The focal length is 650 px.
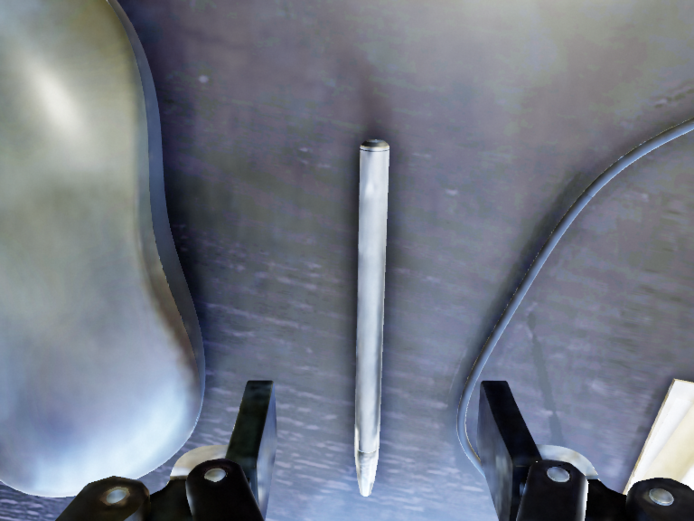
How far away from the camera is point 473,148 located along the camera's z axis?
209 mm

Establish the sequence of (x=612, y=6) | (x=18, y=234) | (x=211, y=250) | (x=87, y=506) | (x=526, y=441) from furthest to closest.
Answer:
(x=211, y=250) > (x=612, y=6) > (x=18, y=234) > (x=526, y=441) > (x=87, y=506)

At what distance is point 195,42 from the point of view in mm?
198

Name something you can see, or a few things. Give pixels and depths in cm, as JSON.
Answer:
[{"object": "white flat rectangle", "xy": [673, 408], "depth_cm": 23.8}, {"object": "pen", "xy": [369, 427], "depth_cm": 23.4}]

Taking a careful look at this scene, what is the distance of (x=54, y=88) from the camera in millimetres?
163

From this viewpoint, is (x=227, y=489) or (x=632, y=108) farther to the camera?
(x=632, y=108)

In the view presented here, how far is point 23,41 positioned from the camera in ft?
0.523

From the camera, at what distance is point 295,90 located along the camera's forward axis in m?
0.203

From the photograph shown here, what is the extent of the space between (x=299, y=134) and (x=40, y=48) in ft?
0.256

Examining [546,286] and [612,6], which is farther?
[546,286]

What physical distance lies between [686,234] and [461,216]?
3.03 inches

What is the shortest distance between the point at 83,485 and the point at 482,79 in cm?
18.1

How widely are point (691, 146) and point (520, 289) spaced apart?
0.071 m

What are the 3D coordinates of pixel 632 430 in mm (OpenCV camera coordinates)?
(108, 64, 246)

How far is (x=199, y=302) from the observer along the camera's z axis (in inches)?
8.97

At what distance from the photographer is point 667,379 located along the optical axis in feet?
0.782

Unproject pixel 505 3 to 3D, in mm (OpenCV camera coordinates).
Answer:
(48, -77, 194)

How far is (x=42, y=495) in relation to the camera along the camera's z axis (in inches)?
8.32
